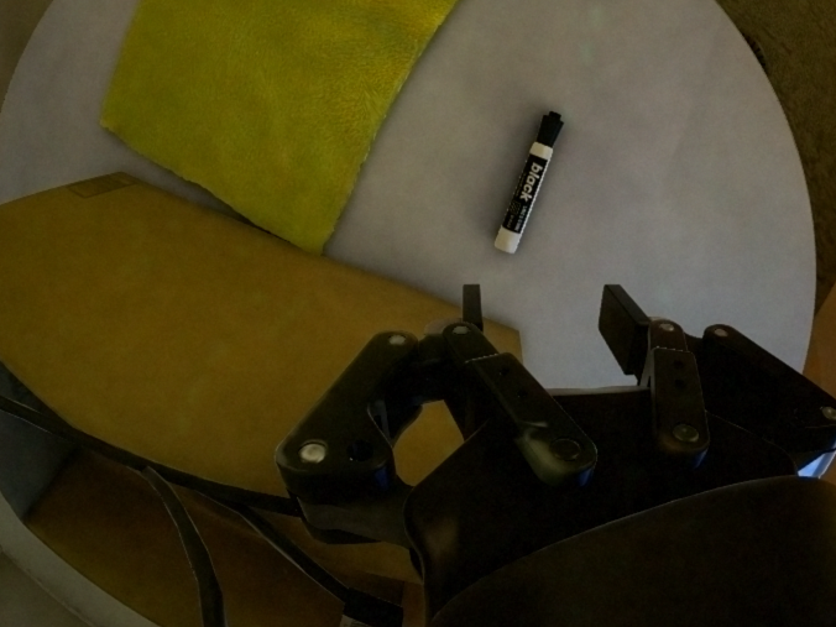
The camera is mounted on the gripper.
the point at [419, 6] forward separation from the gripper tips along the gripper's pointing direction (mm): 179
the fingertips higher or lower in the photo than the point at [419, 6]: lower
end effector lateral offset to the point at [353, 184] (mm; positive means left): +128
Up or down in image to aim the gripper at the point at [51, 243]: up
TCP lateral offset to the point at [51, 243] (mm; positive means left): +325
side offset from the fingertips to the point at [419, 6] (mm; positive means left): +69
